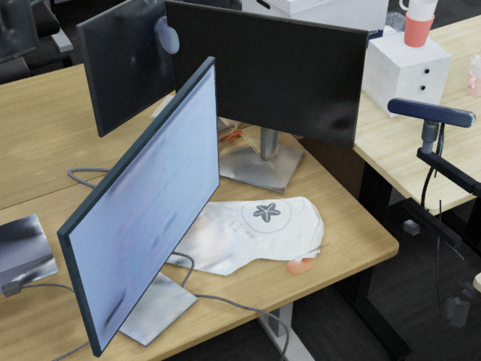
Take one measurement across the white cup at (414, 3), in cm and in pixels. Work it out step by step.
Real span ≈ 10.4 cm
Opposite edges: (399, 0), (435, 9)
Span in the image = √((435 − 399)² + (9 − 0)²) = 37 px
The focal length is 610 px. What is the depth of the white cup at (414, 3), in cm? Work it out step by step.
Distance from the camera = focal length × real span / span in the image = 610 × 10.4 / 37 = 171.5 cm
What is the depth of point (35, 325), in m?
1.44
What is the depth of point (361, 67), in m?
1.44
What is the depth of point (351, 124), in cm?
156.3
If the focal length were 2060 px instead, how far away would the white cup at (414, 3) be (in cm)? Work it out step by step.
Distance from the camera = focal length × real span / span in the image = 2060 × 10.4 / 37 = 579.0 cm
